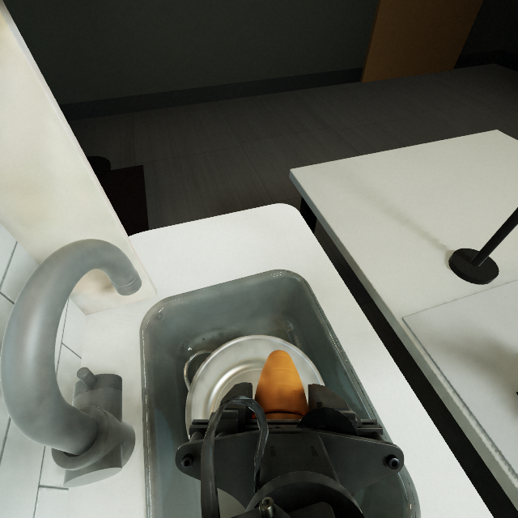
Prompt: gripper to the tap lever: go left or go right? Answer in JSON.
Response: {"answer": "left"}

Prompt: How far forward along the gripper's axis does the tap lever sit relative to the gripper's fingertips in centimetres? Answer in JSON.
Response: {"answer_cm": 1.1}

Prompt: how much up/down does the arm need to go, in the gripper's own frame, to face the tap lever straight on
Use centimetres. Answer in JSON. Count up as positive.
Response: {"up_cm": 0.6}

